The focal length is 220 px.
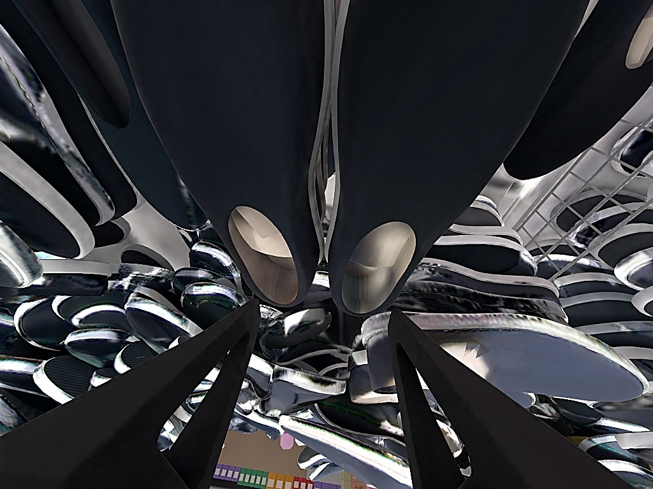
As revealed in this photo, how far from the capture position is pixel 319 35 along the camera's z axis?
0.09 m

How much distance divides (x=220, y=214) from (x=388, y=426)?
411mm

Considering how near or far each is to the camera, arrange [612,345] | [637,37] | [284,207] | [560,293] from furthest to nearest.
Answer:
[560,293]
[612,345]
[637,37]
[284,207]

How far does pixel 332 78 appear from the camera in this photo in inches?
4.55

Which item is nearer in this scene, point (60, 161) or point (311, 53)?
point (311, 53)

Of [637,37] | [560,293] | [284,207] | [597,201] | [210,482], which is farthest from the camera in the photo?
[560,293]

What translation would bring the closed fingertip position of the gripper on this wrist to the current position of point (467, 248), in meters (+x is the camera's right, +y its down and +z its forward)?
(0.201, -0.029, 0.198)

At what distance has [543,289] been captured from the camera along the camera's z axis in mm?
270

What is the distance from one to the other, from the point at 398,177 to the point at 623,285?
0.60 meters

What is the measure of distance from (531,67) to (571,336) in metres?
0.25

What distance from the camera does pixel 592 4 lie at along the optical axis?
0.21 meters

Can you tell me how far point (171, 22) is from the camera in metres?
0.07

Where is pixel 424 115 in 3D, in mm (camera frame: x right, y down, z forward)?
(37, -49, 81)

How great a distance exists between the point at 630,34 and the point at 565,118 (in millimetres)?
66

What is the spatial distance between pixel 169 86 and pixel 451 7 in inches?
3.99

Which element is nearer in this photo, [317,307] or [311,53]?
[311,53]

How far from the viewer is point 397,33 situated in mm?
72

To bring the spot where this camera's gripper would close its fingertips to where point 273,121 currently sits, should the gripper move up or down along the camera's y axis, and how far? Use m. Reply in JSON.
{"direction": "up", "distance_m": 0.085}

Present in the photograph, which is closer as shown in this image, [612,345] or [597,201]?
[612,345]

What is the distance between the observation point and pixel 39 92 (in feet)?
0.58

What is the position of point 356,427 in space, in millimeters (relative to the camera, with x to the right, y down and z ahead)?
(48, 298, 350)

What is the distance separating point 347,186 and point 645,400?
49.2 centimetres

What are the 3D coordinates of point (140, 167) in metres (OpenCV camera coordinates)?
(-0.174, -0.072, 0.202)

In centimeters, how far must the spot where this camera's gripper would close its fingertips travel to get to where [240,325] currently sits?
4.0

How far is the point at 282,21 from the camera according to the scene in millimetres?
75

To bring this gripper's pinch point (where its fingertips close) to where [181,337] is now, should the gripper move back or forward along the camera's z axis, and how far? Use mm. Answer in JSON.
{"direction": "forward", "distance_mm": 172}

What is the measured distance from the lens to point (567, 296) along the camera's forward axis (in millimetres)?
409
